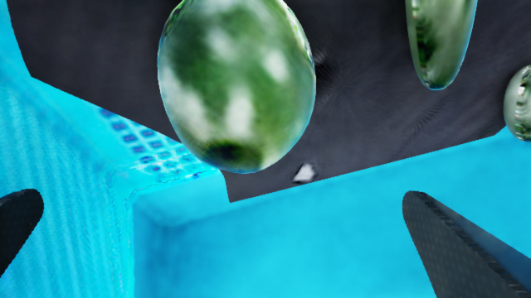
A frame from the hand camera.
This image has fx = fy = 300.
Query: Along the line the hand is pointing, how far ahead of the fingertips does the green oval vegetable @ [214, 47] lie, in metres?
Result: 0.035
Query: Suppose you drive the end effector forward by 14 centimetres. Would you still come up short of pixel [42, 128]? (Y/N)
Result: N.
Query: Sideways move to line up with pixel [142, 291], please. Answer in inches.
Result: 2.8 left
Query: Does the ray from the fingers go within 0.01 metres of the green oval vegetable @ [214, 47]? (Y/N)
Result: N.
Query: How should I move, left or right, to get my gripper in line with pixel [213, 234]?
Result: left
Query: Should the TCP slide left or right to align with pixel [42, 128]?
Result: left
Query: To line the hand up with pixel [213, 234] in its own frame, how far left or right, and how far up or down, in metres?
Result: 0.029 left, then 0.122 down
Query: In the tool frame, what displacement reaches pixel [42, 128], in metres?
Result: 0.097 left, then 0.017 down, then 0.069 forward
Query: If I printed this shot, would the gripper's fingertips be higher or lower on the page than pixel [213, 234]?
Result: Higher.
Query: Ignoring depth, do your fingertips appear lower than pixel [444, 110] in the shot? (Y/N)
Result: Y.
